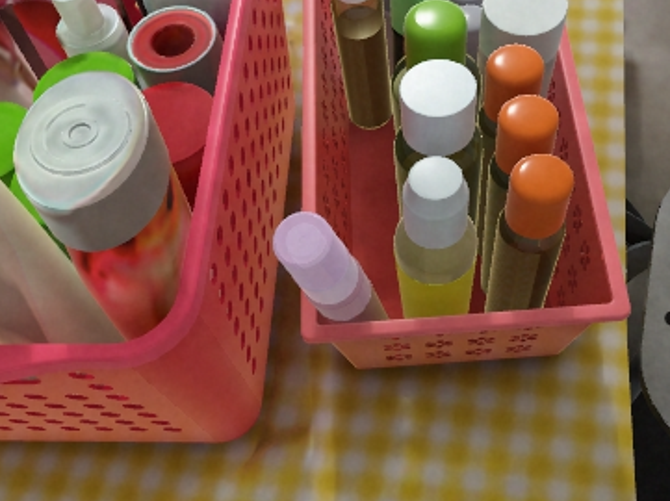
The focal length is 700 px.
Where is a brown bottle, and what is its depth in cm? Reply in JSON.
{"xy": [370, 80], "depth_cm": 38.0}
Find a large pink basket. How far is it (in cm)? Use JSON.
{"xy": [223, 370], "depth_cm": 27.0}
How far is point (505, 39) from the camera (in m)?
0.284
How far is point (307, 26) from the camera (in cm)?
35.0
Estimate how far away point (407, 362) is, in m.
0.343
